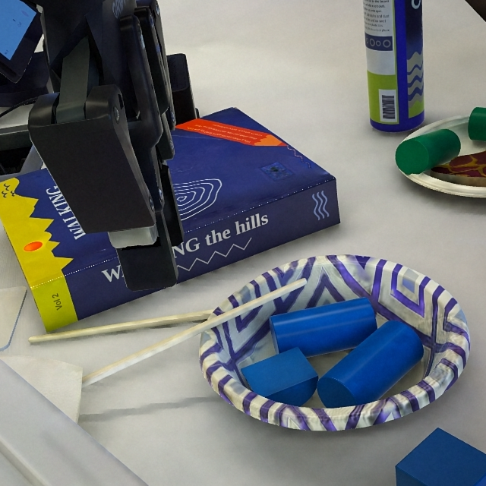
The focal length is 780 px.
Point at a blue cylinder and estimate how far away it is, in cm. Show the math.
Pixel: (373, 362)
Edge pixels: (353, 349), (388, 390)
Apparent size = sqrt((388 - 353)^2 + (390 - 349)^2) = 54 px
Real size: about 2.9 cm
Distance from the camera = focal length * real size / apparent size = 780 * 2.9 / 54 = 41.9 cm
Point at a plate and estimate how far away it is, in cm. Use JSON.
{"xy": [437, 184], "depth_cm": 60.6}
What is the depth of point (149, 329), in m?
0.539
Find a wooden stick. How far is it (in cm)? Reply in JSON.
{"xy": [128, 359], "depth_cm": 46.6}
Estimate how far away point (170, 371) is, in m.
0.496
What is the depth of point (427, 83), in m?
0.826
